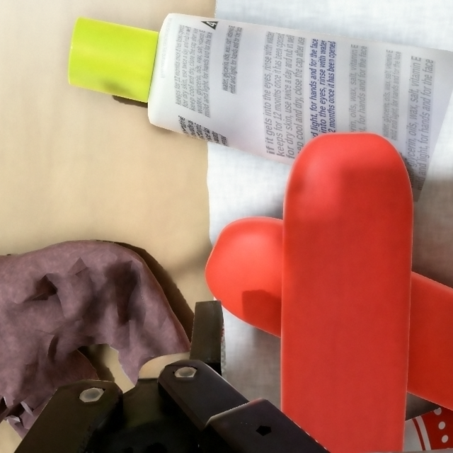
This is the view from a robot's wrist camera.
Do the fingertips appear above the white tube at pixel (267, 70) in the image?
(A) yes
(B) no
B

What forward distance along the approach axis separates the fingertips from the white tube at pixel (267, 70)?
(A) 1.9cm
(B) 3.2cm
A

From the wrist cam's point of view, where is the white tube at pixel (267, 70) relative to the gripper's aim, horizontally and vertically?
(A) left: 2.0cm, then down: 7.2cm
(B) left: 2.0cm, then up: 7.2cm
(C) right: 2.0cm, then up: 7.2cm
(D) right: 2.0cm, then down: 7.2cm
B

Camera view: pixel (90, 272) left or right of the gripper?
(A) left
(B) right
A

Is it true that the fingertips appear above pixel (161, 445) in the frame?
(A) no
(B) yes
B

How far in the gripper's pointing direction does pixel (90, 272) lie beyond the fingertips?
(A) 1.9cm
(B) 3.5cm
B

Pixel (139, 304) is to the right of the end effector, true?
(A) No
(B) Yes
A

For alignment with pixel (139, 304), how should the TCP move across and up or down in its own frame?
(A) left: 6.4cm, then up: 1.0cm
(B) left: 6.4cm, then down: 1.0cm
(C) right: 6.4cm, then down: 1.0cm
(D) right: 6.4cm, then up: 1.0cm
B

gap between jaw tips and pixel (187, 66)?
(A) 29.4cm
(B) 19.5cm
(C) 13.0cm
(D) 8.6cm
D

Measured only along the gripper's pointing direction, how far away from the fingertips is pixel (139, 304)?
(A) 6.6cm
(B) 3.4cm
B

